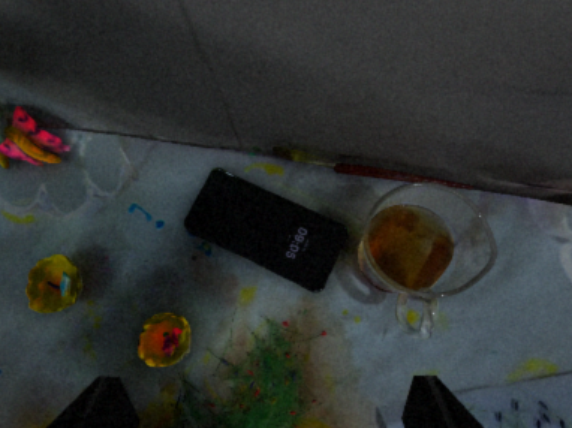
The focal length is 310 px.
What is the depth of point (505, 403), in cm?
28.9
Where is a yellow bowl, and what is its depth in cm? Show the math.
Pixel: (42, 295)
Endpoints: (25, 289), (82, 277)
Size in pixels = √((82 - 25)² + (289 - 277)²) = 58 px
Actual size ≈ 6.2 cm
Depth = focal length × actual size / size in pixels = 310 × 6.2 / 58 = 33.1 cm
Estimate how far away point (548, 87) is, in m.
0.21
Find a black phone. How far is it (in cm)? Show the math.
Pixel: (312, 247)
Endpoints: (197, 195), (335, 261)
Size in pixels = √((335 - 197)² + (261 - 195)²) = 153 px
Actual size ≈ 16.3 cm
Depth = focal length × actual size / size in pixels = 310 × 16.3 / 153 = 33.0 cm
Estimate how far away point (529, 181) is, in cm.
33.0
